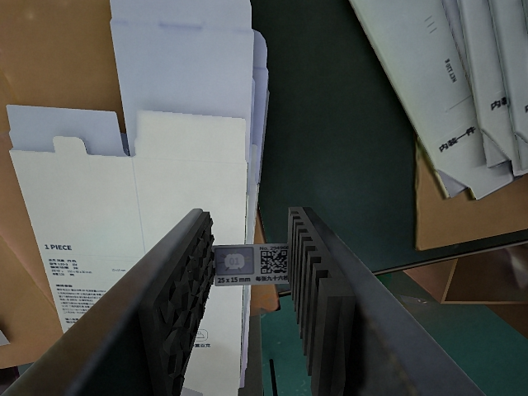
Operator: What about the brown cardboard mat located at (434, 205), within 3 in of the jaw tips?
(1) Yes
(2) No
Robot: (2) No
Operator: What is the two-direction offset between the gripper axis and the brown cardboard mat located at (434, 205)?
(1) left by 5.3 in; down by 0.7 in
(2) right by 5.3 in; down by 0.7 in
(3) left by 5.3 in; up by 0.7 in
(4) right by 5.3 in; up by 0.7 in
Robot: (2) right by 5.3 in; down by 0.7 in
